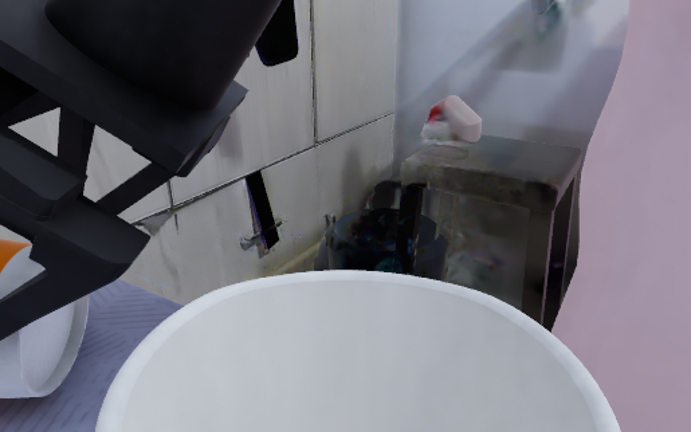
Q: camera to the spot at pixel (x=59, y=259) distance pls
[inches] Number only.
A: 5.0
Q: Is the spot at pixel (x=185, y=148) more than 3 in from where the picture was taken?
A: yes
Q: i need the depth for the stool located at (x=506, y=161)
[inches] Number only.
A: 31.2
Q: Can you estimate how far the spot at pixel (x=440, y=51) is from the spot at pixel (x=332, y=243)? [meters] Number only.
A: 0.524
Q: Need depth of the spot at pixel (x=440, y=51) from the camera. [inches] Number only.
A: 46.1
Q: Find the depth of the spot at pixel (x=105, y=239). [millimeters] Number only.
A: 131
